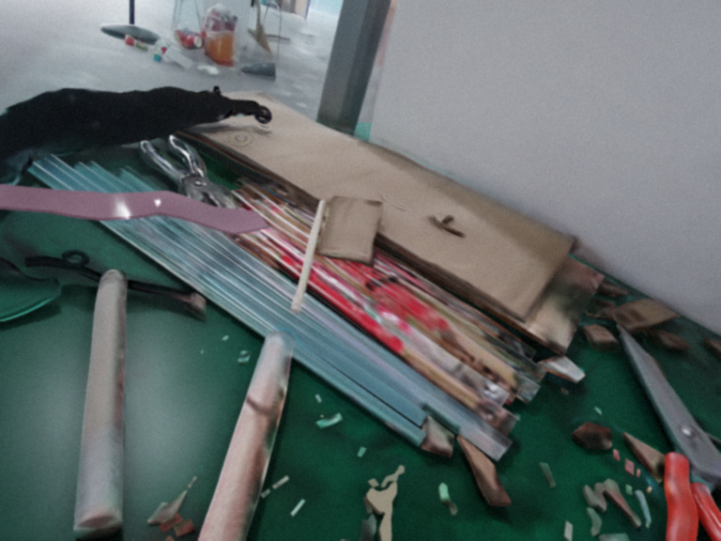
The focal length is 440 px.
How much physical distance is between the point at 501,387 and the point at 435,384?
0.040 metres

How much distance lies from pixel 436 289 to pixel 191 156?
0.702ft

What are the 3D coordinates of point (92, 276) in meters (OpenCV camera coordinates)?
(-0.134, 0.003, 0.222)

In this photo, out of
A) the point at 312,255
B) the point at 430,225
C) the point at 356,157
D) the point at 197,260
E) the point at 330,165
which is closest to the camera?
the point at 197,260

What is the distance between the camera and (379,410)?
0.204m

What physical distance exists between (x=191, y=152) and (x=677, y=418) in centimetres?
37.6

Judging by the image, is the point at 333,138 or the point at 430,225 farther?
the point at 333,138

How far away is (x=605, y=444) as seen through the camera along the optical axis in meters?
0.231

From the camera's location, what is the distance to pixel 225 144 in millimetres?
376

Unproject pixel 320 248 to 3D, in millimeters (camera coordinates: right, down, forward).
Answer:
(-26, -15, 294)

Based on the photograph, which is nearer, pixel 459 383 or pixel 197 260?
pixel 459 383

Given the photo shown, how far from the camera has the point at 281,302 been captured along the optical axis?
24.7 cm

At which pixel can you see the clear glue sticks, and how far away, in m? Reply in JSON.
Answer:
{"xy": [361, 339], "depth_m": 0.237}

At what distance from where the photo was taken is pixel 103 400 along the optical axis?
16.1cm

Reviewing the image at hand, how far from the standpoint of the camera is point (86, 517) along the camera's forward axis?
131 mm

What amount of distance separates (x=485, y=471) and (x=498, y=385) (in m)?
0.057

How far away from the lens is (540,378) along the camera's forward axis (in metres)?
0.248

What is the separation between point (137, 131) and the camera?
1.105ft
